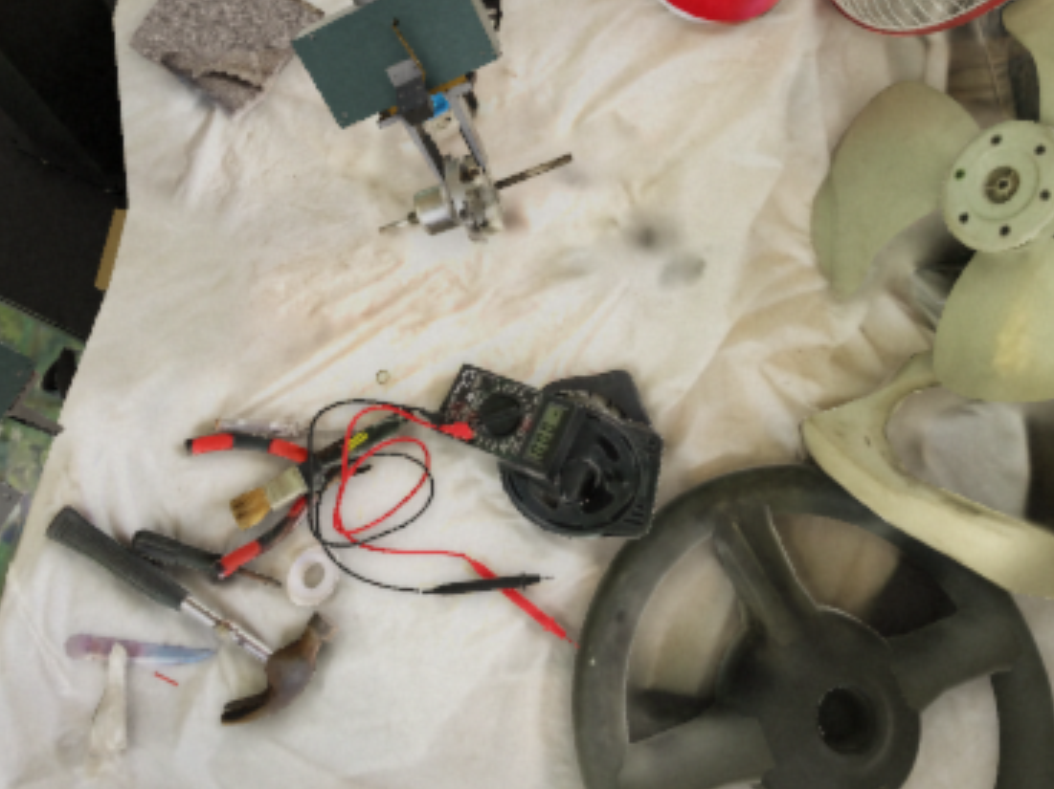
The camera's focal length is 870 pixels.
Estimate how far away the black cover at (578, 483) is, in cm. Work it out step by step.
Physical span ≈ 11.2 cm
Edge pixels: (555, 533), (611, 416)
Span in the image = sqrt((611 - 555)^2 + (533 - 416)^2) = 130 px
Distance = focal length * physical span / span in the image = 870 * 11.2 / 130 = 75.0 cm
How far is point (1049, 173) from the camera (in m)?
0.703
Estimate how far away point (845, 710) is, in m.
0.709
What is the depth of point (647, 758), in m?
0.694
